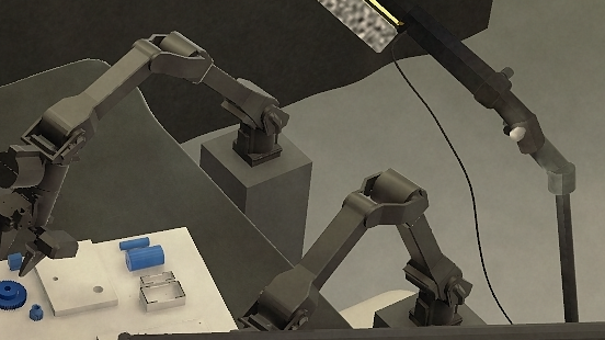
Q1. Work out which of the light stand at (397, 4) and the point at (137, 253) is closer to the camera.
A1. the light stand at (397, 4)

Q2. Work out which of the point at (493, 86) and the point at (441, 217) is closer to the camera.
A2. the point at (493, 86)

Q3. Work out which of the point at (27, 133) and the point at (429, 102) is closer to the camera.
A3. the point at (27, 133)

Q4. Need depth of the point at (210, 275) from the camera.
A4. 13.0 feet

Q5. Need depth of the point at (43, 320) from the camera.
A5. 12.6 feet

